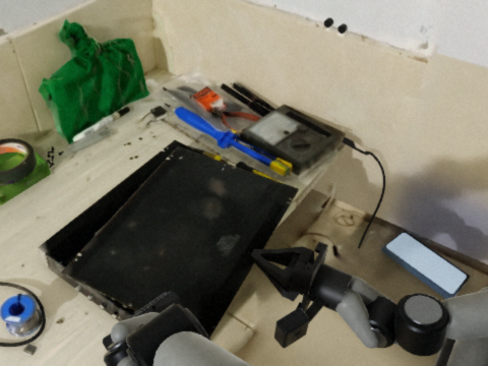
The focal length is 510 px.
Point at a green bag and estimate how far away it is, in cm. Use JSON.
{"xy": [66, 95], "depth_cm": 98.7}
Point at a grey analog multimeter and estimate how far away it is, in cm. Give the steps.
Location: (281, 130)
Edges: (261, 117), (324, 159)
Apparent size = sqrt((324 - 261)^2 + (159 - 117)^2) = 76 px
Actual size ≈ 15.7 cm
Depth = focal length * actual size / apparent size = 510 * 15.7 / 76 = 105.4 cm
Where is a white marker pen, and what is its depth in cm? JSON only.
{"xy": [96, 126], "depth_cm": 106.0}
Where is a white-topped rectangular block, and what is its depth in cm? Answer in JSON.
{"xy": [425, 259], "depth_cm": 103.1}
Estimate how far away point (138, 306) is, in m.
0.709
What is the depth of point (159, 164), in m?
0.930
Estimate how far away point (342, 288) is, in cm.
69.8
